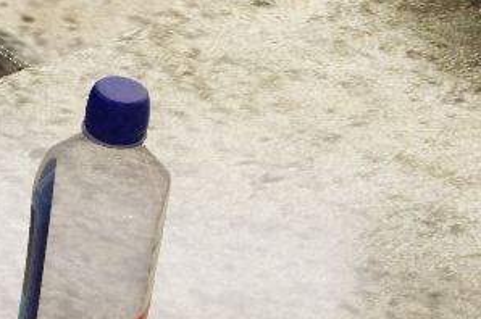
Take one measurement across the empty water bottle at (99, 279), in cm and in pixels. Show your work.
Real span ≈ 6.3 cm
Edge pixels: (24, 266), (153, 289)
Span in the image = √((153 − 24)² + (289 − 266)²) = 131 px
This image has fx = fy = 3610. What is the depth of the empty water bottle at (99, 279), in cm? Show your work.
Depth = focal length × real span / span in the image = 3610 × 6.3 / 131 = 173.6 cm
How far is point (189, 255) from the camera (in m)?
1.91
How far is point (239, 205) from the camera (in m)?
1.96
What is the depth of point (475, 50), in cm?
212.4
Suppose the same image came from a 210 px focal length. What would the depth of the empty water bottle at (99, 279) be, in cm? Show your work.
Depth = focal length × real span / span in the image = 210 × 6.3 / 131 = 10.1 cm
